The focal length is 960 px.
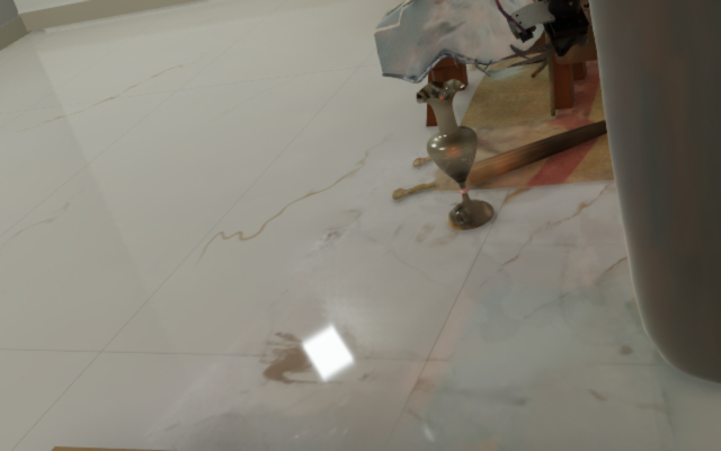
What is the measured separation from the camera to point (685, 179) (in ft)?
3.238

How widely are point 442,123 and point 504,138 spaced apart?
36.6 centimetres

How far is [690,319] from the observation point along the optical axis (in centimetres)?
108.4

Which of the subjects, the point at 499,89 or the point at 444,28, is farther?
the point at 499,89

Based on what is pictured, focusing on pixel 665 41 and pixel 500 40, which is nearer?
pixel 665 41

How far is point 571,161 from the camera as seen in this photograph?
1.738m

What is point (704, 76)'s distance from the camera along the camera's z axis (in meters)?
0.921

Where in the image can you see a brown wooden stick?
(595, 129)

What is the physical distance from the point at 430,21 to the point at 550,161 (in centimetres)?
40.1

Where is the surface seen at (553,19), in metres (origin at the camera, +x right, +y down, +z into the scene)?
(0.345, -0.367, 1.707)

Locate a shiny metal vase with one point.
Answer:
[460, 141]

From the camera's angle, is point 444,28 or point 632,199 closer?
point 632,199

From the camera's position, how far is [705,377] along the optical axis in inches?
44.72

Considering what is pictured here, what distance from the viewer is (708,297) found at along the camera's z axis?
105.2 cm

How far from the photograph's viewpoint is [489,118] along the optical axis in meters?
2.005

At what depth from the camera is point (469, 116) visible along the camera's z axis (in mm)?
2044

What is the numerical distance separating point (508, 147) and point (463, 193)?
271 mm

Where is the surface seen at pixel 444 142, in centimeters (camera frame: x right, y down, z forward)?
(13.8, -13.6, 157.1)

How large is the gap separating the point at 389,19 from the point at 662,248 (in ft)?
3.569
